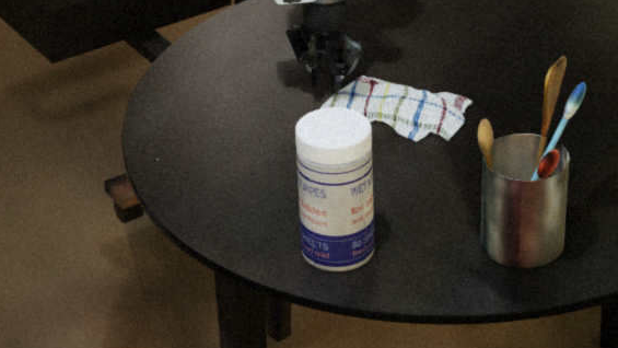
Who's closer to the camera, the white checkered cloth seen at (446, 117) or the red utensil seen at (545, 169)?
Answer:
red utensil
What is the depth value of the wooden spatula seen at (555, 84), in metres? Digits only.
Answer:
2.46
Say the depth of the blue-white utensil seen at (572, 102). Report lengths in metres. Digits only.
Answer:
2.46
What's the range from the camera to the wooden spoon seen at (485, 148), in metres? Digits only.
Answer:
2.44
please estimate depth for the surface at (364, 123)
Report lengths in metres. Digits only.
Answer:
2.43
